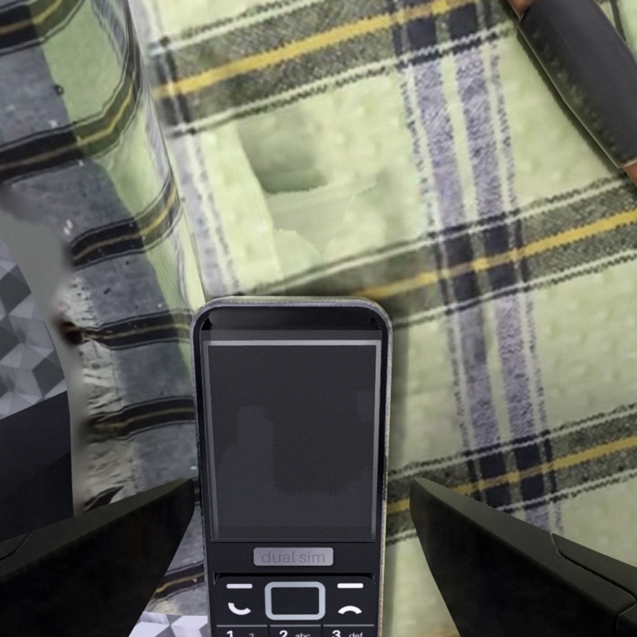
Is the surface at 57,419 still farther away than 20 centimetres along the line the tool tip is pointing? (Y/N) Y
Which way to the surface at 70,468 from the tool tip, left or right? Left
How far must I push the gripper forward so the fingertips line up with the surface at 17,437, in centimeters? Roughly is fine. Say it as you would aloud. Twenty-one centimetres
Would the gripper have to move left or right to meet the surface at 57,419? Left
What lateral offset separates the surface at 17,437 from the gripper's fingertips, in centimeters? Roughly is fine. Say it as you would aloud. Left thirty-one centimetres
